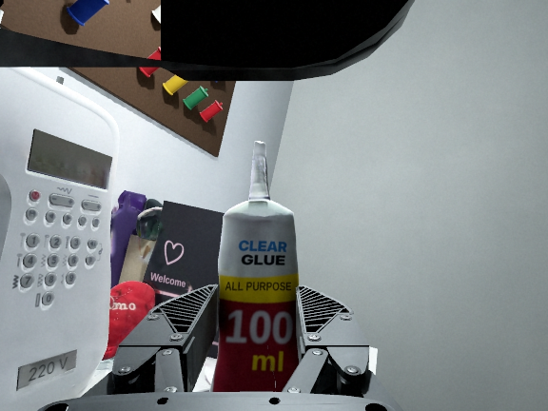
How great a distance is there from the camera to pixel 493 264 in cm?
123.4

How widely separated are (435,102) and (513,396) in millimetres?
1091

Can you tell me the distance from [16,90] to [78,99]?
60 millimetres

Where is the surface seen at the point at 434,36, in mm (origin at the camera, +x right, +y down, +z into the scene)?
(659, -693, 1418)

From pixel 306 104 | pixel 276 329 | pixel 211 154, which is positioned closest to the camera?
pixel 276 329

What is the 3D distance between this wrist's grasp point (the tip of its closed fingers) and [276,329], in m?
0.02

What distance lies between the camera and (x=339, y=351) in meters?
0.12

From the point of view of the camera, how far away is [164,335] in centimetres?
13.7

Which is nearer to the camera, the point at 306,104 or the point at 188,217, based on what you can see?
the point at 188,217

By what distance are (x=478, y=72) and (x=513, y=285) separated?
813 millimetres

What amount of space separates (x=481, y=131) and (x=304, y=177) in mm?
704

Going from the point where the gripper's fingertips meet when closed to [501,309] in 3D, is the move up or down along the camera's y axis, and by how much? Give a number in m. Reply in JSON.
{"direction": "down", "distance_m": 0.309}

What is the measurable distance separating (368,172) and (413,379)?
0.80m

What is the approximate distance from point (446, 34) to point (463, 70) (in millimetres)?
174

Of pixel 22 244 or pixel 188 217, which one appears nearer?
pixel 22 244

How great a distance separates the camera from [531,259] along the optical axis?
1199mm

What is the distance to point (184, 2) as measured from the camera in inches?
0.66

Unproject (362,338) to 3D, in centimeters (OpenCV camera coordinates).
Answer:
(3.4, 5.1, 13.3)

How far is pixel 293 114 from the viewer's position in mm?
1571

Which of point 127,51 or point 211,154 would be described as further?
point 211,154

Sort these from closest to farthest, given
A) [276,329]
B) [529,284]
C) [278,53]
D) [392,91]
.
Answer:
1. [278,53]
2. [276,329]
3. [529,284]
4. [392,91]

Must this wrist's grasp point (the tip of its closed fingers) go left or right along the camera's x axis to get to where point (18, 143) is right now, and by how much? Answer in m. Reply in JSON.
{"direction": "left", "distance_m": 0.178}

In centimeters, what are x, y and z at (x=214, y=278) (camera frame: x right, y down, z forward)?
(-10.1, 12.4, 59.5)

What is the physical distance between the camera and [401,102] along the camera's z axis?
55.99 inches

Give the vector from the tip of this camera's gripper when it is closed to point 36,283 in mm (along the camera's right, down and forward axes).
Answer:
(-174, 3, 73)

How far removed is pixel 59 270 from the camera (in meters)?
0.29

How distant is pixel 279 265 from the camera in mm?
188
